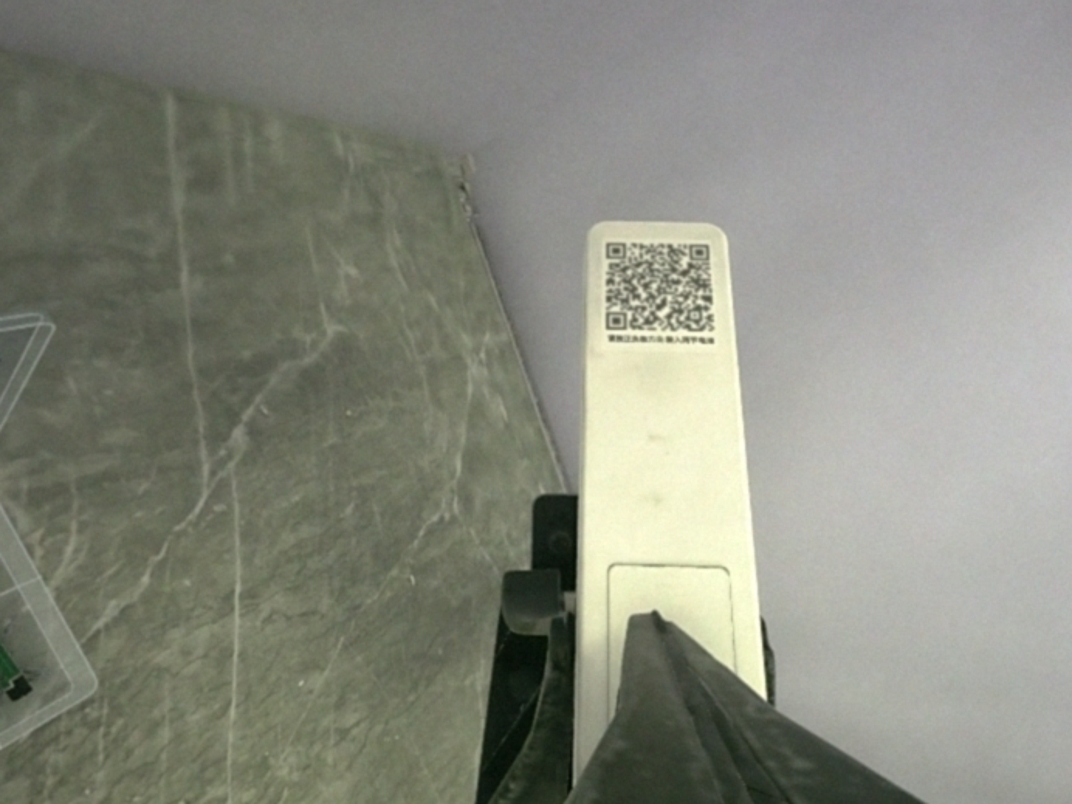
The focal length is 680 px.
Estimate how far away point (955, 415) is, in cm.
63.8
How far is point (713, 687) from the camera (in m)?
0.078
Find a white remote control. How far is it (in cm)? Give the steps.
Pixel: (668, 501)
Edges: (579, 503), (749, 506)
Apparent span = sqrt((749 - 579)^2 + (506 - 503)^2) = 170 px
Real span ≈ 3.5 cm
Distance from the camera = focal length * real span / apparent span = 680 * 3.5 / 170 = 14.0 cm
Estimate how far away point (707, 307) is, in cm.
16.0
